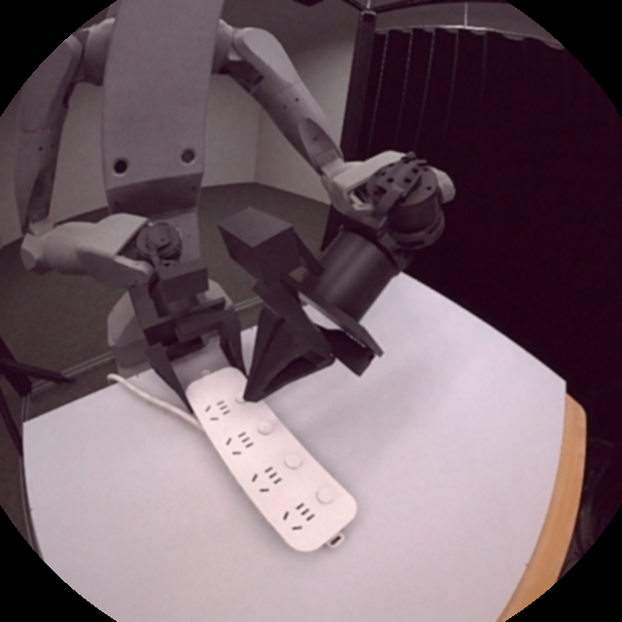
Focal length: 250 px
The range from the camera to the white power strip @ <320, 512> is 6.2 inches.
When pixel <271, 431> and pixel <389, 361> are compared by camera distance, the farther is pixel <389, 361>.
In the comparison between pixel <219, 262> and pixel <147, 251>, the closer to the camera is pixel <147, 251>.
